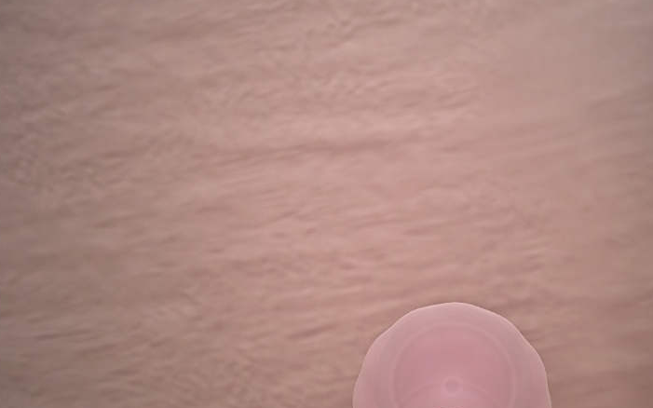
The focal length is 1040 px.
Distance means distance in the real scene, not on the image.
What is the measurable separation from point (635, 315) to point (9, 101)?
30.6 cm

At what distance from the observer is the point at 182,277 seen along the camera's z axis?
48.8 centimetres

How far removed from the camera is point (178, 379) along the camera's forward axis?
0.490 metres

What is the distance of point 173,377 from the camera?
1.607 ft

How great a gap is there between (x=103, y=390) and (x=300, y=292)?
0.105 metres

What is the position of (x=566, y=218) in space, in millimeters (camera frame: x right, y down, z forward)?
(109, 6, 464)

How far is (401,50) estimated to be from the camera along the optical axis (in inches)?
18.60

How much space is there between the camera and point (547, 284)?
0.466 meters

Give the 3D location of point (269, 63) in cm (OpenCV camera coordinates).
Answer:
(-2.6, -6.4, 48.1)

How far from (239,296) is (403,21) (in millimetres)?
147

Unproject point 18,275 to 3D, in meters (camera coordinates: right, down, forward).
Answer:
(-0.145, 0.034, 0.499)

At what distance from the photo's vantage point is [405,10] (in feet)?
1.548

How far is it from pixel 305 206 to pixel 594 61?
5.77 inches

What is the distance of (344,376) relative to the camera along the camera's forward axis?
479 millimetres

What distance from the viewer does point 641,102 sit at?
1.505 ft

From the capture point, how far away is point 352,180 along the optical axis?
477 millimetres

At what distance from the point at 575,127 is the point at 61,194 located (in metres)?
0.240

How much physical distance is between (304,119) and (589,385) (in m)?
0.178
